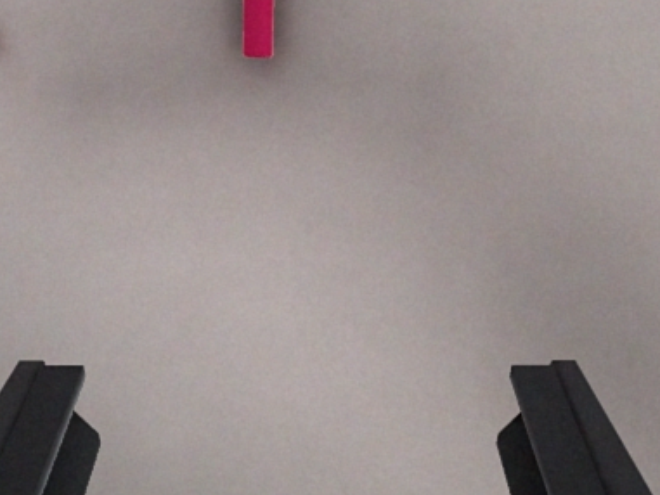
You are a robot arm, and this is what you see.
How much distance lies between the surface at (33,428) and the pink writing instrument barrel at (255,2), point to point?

Around 163 mm.

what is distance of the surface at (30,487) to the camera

The camera is 109 mm from the surface at (30,487).

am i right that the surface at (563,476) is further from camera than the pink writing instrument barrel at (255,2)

no

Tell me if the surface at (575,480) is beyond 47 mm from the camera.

yes

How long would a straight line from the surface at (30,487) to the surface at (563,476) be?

I'd say 82 mm.

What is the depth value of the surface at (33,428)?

The depth is 118 mm.

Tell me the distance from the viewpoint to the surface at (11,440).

Roughly 116 mm from the viewpoint.

